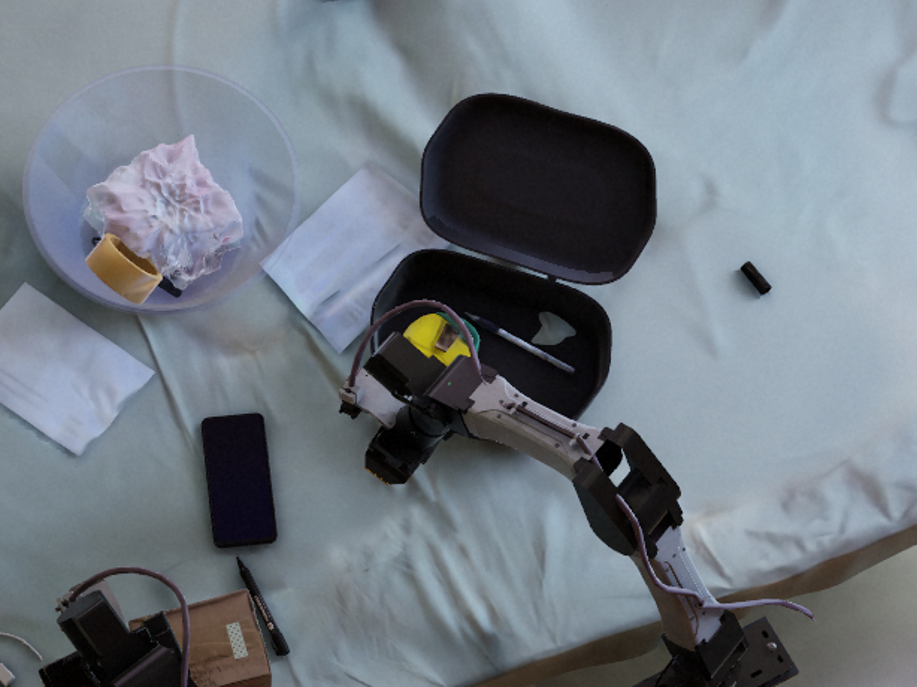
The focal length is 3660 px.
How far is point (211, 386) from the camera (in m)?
4.520
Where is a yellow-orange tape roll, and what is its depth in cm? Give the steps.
Position in the image: (133, 275)
Opposite edges: (94, 247), (152, 291)
Apparent size = √((152 - 94)² + (291 - 247)²) = 73 px
True size ≈ 8.8 cm
Depth = focal length · true size / apparent size = 3660 · 8.8 / 73 = 441.2 cm
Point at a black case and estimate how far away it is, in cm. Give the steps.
Position in the image: (478, 191)
Opposite edges: (421, 215), (615, 280)
Apparent size = √((615 - 421)² + (280 - 215)²) = 205 px
True size ≈ 25.4 cm
Depth = focal length · true size / apparent size = 3660 · 25.4 / 205 = 453.5 cm
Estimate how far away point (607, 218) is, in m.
4.550
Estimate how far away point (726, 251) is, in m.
4.651
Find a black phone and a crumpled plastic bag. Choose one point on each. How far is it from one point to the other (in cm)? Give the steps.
Black phone: at (250, 508), depth ≈ 445.3 cm
Crumpled plastic bag: at (157, 205), depth ≈ 451.6 cm
Gap across the image ≈ 38.9 cm
Depth gap = 451.6 - 445.3 = 6.3 cm
Distance = √(gap across the image² + depth gap²) = √(38.9² + 6.3²) = 39.4 cm
